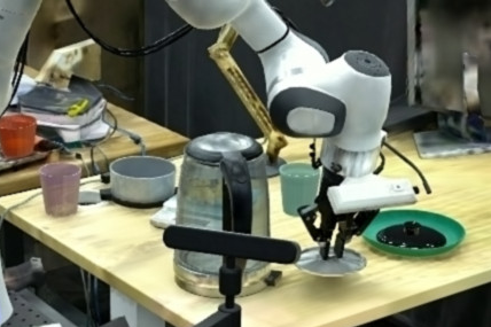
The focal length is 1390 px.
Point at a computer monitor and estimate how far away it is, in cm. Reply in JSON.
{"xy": [476, 80], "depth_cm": 287.7}
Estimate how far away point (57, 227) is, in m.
2.44
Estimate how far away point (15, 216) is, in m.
2.51
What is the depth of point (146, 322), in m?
2.33
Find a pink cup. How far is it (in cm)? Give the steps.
Position in the image: (55, 185)
Opposite edges: (42, 190), (78, 190)
Apparent span = 78 - 42 = 36 px
Real span ≈ 6.4 cm
Depth = focal length * real span / apparent span = 1390 * 6.4 / 36 = 247.1 cm
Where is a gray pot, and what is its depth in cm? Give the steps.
Position in the image: (158, 179)
Opposite edges: (110, 182), (175, 182)
Apparent span = 175 - 110 = 65 px
Real span ≈ 11.9 cm
Depth = focal length * real span / apparent span = 1390 * 11.9 / 65 = 254.5 cm
